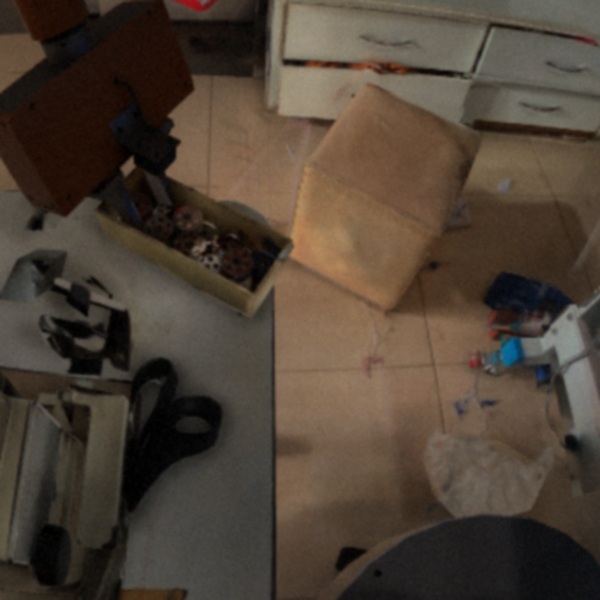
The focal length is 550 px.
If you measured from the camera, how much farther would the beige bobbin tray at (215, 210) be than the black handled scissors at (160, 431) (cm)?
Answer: The beige bobbin tray at (215, 210) is farther by 7.0 cm.
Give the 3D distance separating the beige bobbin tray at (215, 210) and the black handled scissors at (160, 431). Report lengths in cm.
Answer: 18.6 cm or so.
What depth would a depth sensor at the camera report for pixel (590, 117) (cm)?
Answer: Its depth is about 159.9 cm.
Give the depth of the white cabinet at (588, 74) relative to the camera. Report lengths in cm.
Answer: About 146.0 cm.
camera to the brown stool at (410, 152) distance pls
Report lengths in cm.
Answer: It's 107.1 cm away.
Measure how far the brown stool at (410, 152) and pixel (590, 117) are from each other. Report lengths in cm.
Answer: Best guess: 96.1 cm.
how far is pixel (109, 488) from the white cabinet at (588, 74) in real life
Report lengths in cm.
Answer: I get 172.3 cm.
